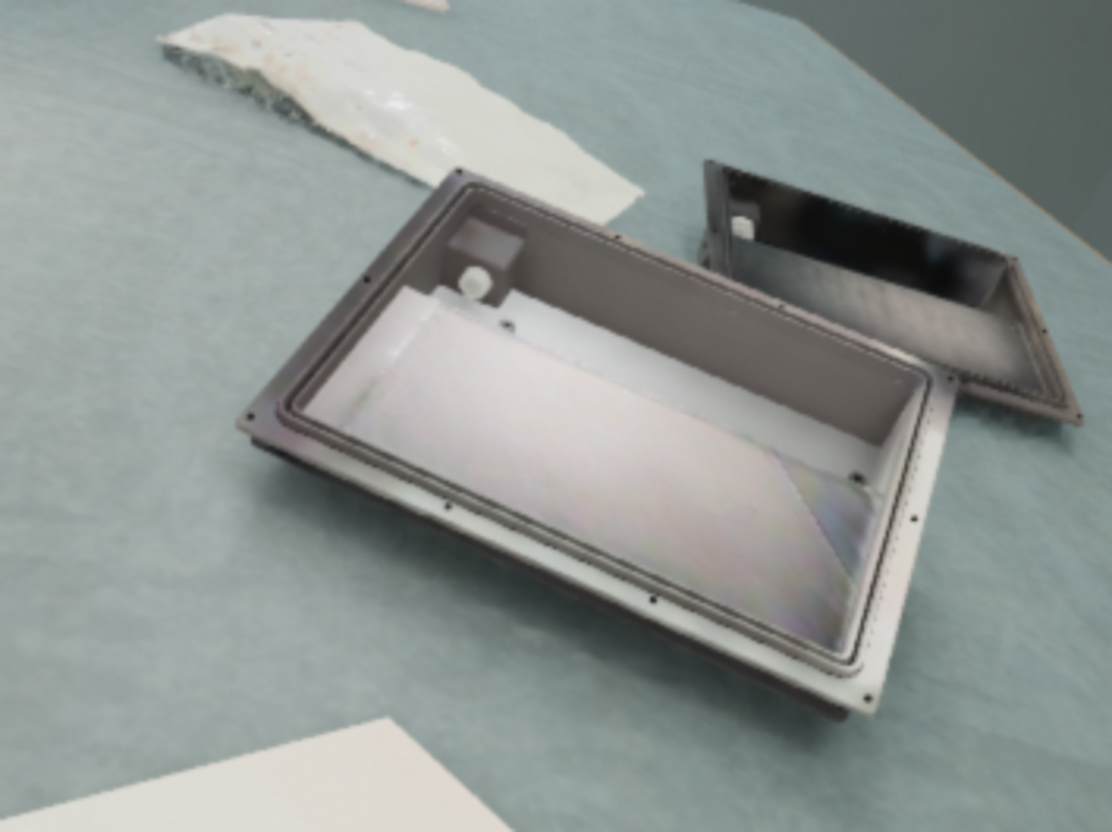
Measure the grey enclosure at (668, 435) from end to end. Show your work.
Real size ≈ 21.7 cm
Edges: (349, 289), (916, 549)
Apparent size = √((916 − 349)² + (549 − 289)²) = 624 px
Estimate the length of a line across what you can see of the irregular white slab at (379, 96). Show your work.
Real size ≈ 28.3 cm
Edges: (214, 18), (621, 210)
Apparent size = √((621 − 214)² + (210 − 18)²) = 450 px
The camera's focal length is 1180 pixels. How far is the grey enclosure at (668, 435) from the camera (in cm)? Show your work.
Depth = focal length × real size ÷ apparent size = 1180 × 21.7 ÷ 624 = 41.0 cm
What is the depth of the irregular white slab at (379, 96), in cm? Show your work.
Depth = focal length × real size ÷ apparent size = 1180 × 28.3 ÷ 450 = 74.2 cm
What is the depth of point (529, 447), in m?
0.400
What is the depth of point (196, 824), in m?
0.291
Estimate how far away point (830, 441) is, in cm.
47.1
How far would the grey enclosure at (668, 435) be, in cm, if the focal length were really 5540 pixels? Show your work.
Depth = focal length × real size ÷ apparent size = 5540 × 21.7 ÷ 624 = 192.7 cm
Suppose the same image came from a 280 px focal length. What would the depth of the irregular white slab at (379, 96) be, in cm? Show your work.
Depth = focal length × real size ÷ apparent size = 280 × 28.3 ÷ 450 = 17.6 cm
